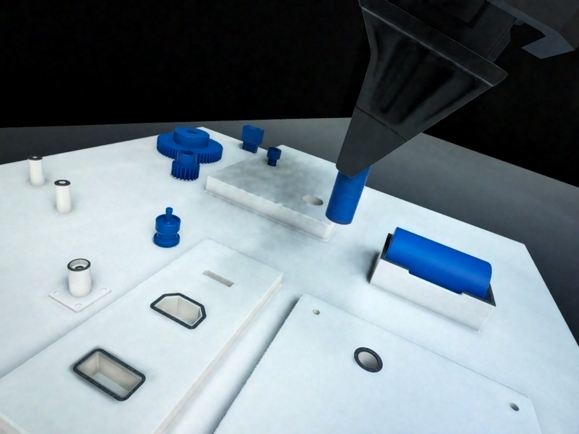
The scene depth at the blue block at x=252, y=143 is 37.5 cm.
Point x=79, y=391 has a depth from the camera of 10.5 cm.
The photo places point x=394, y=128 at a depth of 14.7 cm.
